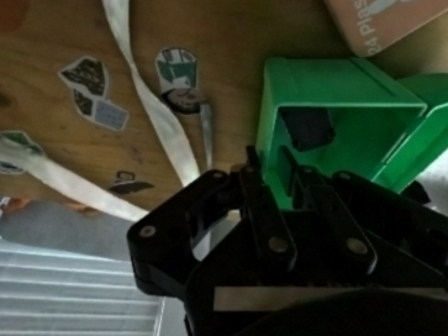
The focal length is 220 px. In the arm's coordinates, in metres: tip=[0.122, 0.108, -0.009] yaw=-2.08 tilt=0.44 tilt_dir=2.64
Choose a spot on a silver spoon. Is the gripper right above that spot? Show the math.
Silver spoon: at (206, 104)
Spot straight below the gripper: (260, 125)
Error right in the picture: about -0.046 m
Error up in the picture: about 0.025 m
Picture right, in the arm's axes = (cos(yaw), sin(yaw)) = (cos(-2.08), sin(-2.08)) = (-0.487, -0.873)
Picture up, in the arm's axes = (-sin(yaw), cos(yaw)) = (0.873, -0.487)
Move = error right * picture right + error up * picture up = -0.046 * (-0.487, -0.873) + 0.025 * (0.873, -0.487) = (0.044, 0.028) m
Goal = tip + move = (0.122, 0.108) + (0.044, 0.028) = (0.166, 0.136) m
Distance to move = sqrt(0.044^2 + 0.028^2) = 0.052 m
Lined up (within 0.02 m)? 0.052 >= 0.02, so no
